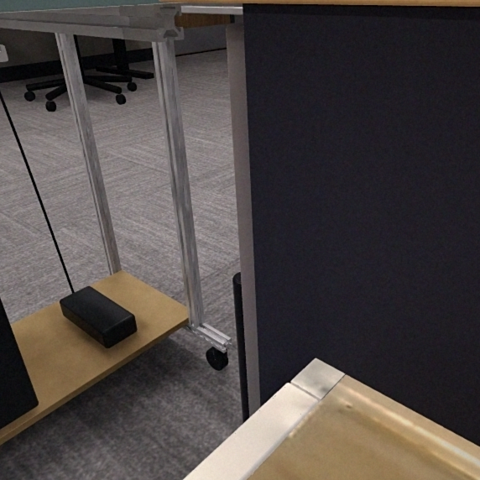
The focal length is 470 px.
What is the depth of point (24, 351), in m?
0.74
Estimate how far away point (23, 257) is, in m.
1.18
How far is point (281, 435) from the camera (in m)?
0.13
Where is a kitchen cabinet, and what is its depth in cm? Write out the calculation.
Position in the image: (250, 448)
Endpoints: (237, 429), (265, 459)
Apparent size = √((265 − 237)² + (459 − 429)²) = 41 px
Actual size ≈ 1.2 cm
Depth = focal length × actual size / apparent size = 470 × 1.2 / 41 = 13.8 cm
